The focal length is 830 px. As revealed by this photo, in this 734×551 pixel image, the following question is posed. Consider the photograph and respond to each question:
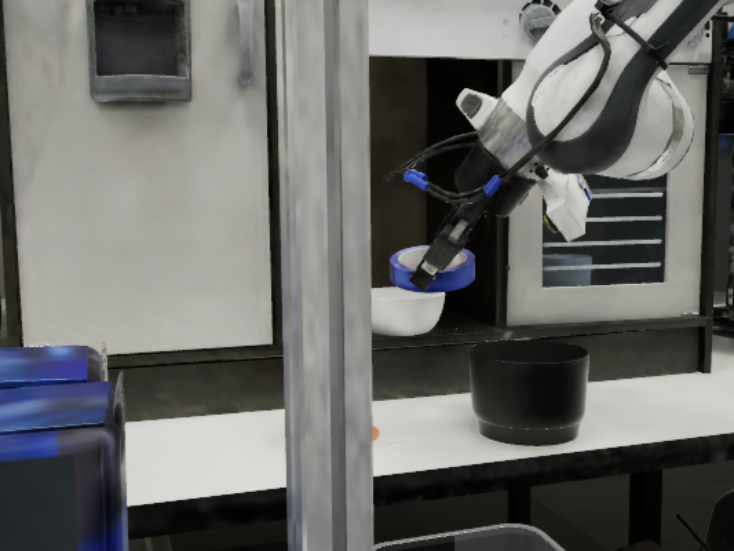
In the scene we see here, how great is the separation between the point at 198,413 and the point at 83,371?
43.6cm

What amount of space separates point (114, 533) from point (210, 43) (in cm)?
63.7

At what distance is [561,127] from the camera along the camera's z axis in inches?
27.02

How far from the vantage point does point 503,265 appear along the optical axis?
107.3 cm

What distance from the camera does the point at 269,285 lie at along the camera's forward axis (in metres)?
0.97

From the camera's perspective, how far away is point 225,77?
936 mm

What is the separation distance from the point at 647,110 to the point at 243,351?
0.52 metres

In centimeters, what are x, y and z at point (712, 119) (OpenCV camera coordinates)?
(46.1, -20.9, 112.1)

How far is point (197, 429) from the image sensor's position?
925 mm

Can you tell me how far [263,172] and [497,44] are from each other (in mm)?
334

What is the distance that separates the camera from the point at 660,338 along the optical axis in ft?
3.76

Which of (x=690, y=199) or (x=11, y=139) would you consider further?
(x=690, y=199)

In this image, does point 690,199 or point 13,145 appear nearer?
point 13,145

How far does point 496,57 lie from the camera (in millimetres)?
1031

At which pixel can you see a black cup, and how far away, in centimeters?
(532, 396), 83.8 centimeters

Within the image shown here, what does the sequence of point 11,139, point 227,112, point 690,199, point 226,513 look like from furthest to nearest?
point 690,199 → point 227,112 → point 11,139 → point 226,513

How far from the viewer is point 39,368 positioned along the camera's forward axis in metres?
0.55

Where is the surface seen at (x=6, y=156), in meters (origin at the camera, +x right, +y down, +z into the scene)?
(-0.385, -0.127, 0.877)
